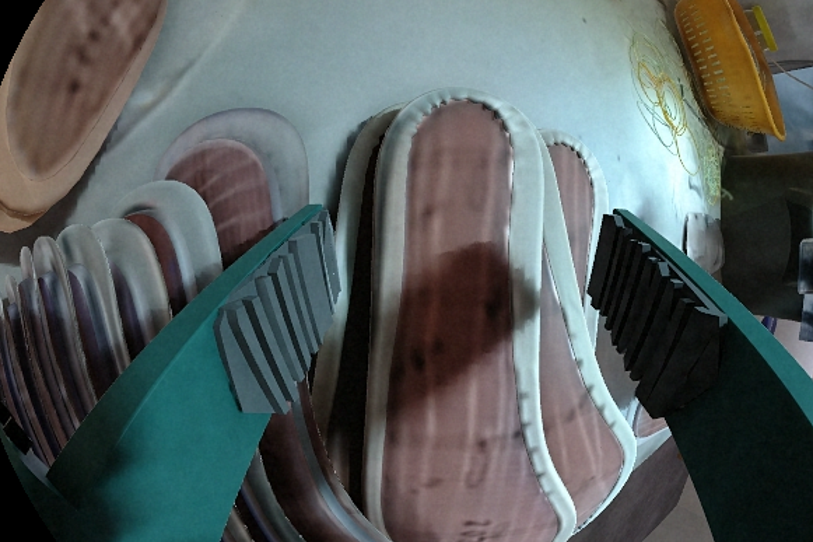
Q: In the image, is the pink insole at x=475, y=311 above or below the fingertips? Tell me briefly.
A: The pink insole at x=475, y=311 appears below the fingertips in the image.
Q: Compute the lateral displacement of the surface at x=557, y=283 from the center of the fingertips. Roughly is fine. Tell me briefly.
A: Probably 3 cm to the right.
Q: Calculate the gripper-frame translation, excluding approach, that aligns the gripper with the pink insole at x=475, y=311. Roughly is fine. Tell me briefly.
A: Roughly 0 cm to the right and 2 cm down.
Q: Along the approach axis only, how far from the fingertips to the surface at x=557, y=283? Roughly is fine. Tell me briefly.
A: Roughly 2 cm ahead of the tips.
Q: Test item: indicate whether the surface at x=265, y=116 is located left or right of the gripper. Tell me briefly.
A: Left!
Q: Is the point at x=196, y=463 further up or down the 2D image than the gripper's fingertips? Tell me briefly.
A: The point at x=196, y=463 is further down in the 2D image.
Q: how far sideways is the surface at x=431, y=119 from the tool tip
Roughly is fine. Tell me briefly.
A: Maybe 1 cm to the left.
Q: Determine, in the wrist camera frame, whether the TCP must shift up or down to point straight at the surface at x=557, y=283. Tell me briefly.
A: Down.
